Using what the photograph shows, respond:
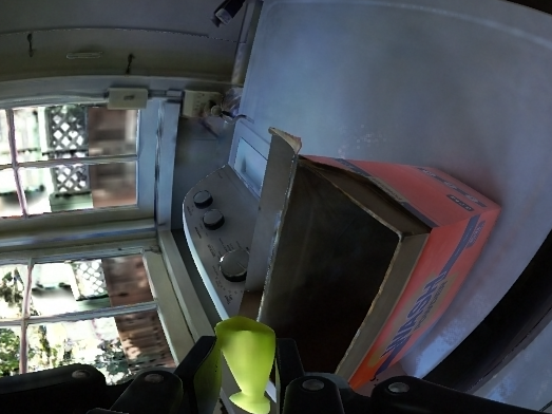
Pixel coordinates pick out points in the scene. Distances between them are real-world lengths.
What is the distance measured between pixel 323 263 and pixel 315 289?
3.7 centimetres

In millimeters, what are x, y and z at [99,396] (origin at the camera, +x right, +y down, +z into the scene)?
(-40, 43, 47)

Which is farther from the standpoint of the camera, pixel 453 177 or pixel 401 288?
pixel 453 177

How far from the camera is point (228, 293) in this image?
0.530 meters

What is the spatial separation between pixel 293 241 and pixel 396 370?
11.74 inches

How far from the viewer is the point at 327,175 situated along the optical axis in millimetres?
190

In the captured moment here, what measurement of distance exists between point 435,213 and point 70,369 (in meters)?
0.215

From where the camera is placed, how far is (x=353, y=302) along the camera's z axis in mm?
381

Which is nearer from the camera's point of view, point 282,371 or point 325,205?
point 282,371

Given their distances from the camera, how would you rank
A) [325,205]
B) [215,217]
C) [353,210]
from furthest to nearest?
[215,217], [353,210], [325,205]

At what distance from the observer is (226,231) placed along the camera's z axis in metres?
0.644

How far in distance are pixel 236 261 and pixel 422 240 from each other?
0.436 meters

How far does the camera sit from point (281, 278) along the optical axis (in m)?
0.266

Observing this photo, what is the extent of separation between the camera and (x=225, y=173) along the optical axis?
0.798 m

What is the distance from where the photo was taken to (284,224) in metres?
0.236

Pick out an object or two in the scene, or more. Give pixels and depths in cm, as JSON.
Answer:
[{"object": "detergent box", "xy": [340, 292], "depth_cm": 34.7}, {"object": "yellow-green utensil", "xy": [248, 357], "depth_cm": 9.9}]

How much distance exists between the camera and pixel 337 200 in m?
0.255

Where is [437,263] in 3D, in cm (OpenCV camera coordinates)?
(12.7, 4.3, 20.1)
